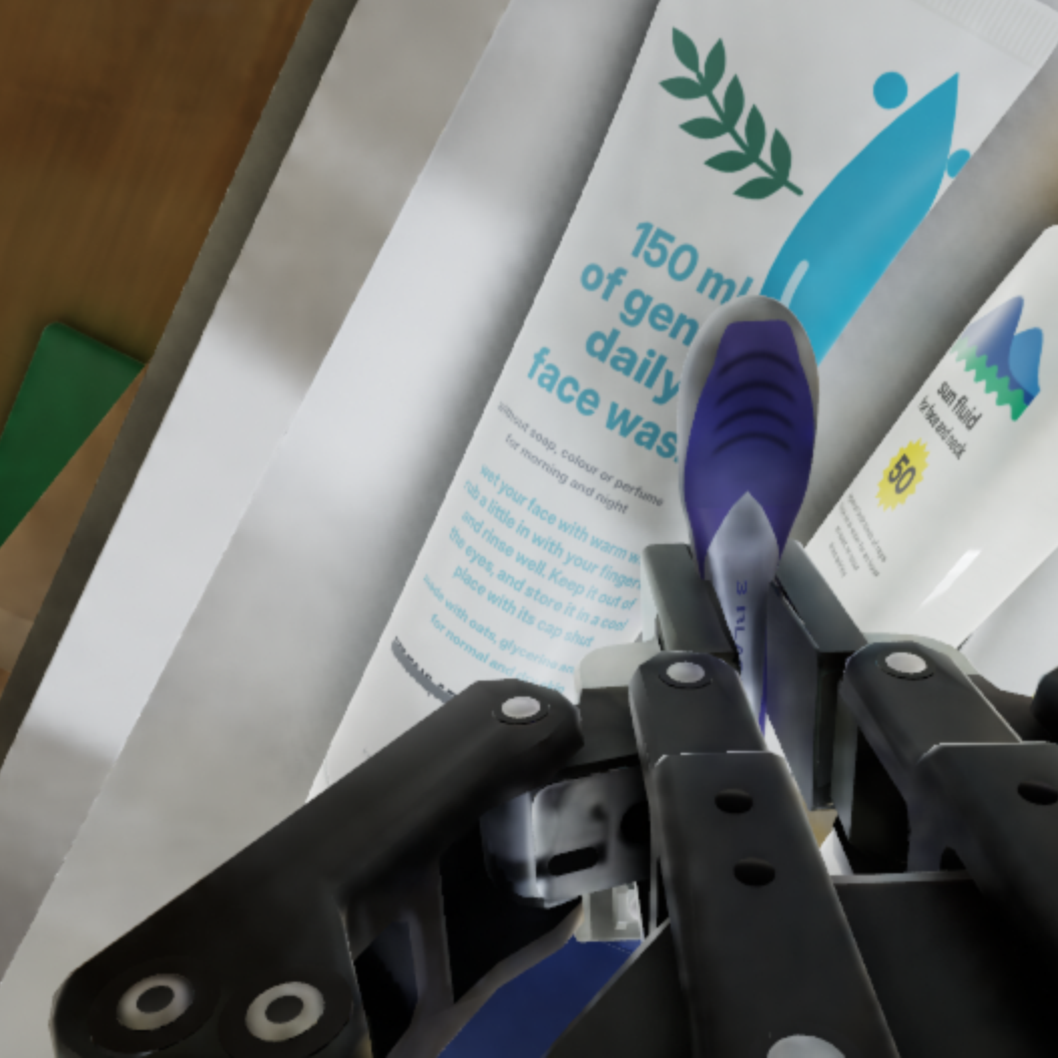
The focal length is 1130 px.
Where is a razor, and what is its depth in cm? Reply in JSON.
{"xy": [759, 428], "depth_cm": 14.1}
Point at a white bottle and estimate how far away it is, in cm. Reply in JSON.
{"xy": [992, 416], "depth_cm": 17.7}
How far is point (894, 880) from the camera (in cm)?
9.4
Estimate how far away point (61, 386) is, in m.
0.938
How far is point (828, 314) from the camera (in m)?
0.179
